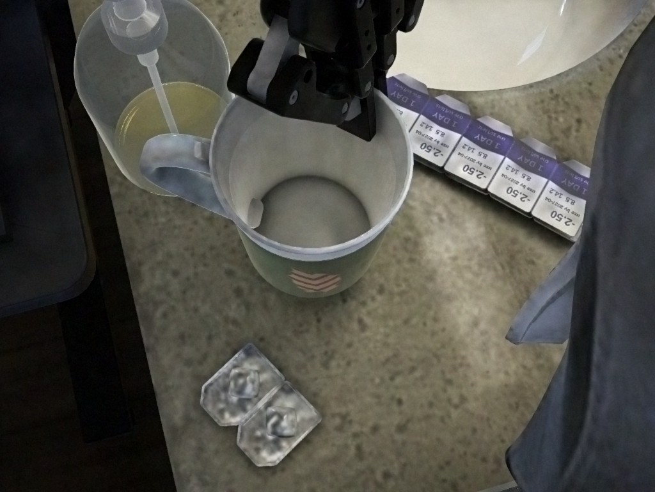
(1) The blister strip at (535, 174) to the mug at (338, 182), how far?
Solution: 120 mm
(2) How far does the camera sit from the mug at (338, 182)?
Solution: 480 mm
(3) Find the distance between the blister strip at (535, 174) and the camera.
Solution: 501 mm
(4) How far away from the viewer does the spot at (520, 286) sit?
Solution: 496 mm
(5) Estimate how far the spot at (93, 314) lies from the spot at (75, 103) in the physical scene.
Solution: 418 mm
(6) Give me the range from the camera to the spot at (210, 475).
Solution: 461 mm
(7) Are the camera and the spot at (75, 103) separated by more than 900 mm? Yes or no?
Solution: Yes
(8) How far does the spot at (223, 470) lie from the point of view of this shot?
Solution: 462 mm
